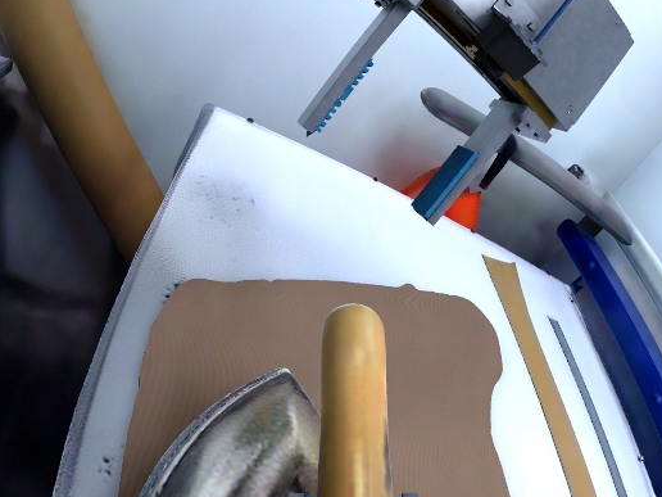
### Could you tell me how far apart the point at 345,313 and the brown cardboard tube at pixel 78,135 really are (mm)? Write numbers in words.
six hundred forty-eight millimetres

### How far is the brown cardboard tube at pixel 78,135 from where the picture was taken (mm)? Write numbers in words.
six hundred forty-three millimetres

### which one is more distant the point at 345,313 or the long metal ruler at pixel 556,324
the long metal ruler at pixel 556,324

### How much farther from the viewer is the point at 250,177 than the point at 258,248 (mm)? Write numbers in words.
eighty-six millimetres

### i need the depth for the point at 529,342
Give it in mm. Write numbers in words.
six hundred millimetres

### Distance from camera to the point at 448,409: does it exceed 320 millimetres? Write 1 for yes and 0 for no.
1

